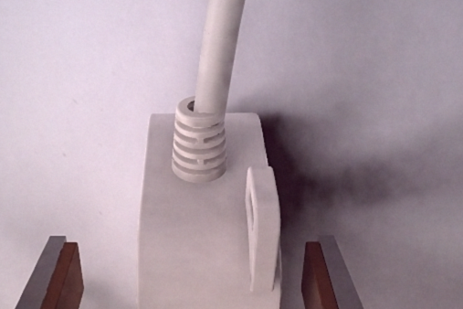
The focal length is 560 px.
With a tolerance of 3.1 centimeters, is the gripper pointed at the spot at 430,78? no
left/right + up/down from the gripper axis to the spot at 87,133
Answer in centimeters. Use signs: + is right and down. -4.7, 1.7
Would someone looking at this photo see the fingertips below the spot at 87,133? yes
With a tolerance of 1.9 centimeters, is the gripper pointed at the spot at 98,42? no
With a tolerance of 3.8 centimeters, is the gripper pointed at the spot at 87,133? no
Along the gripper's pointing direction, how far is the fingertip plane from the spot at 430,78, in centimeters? 1.1
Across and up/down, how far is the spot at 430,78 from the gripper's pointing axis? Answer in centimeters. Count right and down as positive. 5.3, -4.4
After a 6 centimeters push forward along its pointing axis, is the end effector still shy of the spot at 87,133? yes
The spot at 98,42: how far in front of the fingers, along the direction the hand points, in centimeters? 8.8
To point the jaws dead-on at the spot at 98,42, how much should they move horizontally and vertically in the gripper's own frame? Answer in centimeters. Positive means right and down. -3.5, -2.7
